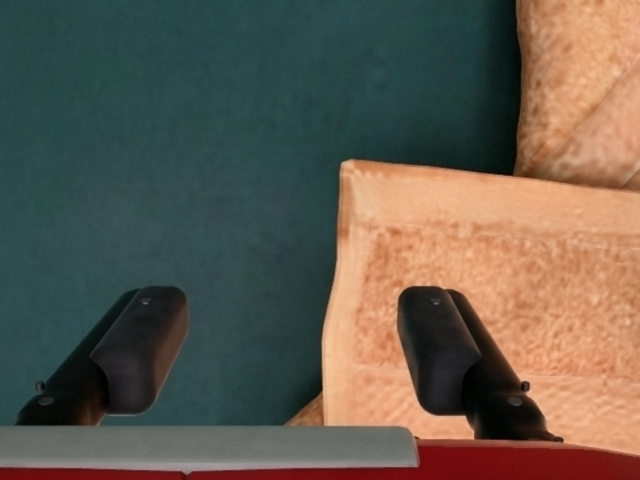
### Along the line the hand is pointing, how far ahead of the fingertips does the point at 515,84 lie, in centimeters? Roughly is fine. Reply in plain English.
Measured along the approach axis, the fingertips are short of the point at 515,84 by 11 centimeters.

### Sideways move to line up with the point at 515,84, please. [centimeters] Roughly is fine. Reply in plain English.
The left-right offset of the point at 515,84 with respect to the end effector is 8 centimeters right.

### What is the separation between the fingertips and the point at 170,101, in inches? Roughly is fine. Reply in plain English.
The Euclidean distance from the gripper fingertips to the point at 170,101 is 5 inches.

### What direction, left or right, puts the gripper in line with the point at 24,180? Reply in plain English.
From the hand's current position, the point at 24,180 is to the left.

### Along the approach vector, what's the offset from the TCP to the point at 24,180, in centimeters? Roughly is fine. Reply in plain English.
In the gripper's forward direction, the gap from the tips to the point at 24,180 measures 11 centimeters.

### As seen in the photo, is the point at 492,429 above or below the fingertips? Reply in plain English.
In the photo, the point at 492,429 is below the fingertips.

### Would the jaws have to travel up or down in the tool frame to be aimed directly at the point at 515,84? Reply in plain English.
In the gripper frame, the vertical direction toward the point at 515,84 is up.

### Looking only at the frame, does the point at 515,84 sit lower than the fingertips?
No.

